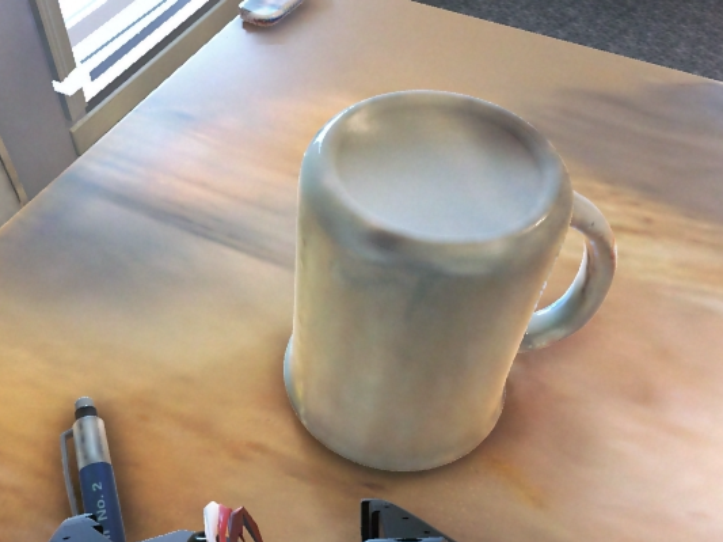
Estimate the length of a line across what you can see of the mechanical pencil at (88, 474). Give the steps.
True size ≈ 1.5 cm
Edge pixels: (64, 479), (112, 470)
Size in pixels = √((112 - 64)² + (479 - 470)²) = 49 px
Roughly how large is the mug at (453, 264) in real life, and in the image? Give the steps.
True size ≈ 11.5 cm
Edge pixels: (438, 465), (467, 95)
Size in pixels = √((467 - 438)² + (465 - 95)²) = 371 px
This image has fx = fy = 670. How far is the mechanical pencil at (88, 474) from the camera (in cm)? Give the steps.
Distance = focal length · true size / size in pixels = 670 · 1.5 / 49 = 20.5 cm
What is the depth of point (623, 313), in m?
0.270
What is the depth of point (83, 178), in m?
0.308
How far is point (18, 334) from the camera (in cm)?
25.3
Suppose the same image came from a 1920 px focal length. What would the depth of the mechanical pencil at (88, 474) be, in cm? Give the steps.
Distance = focal length · true size / size in pixels = 1920 · 1.5 / 49 = 58.8 cm
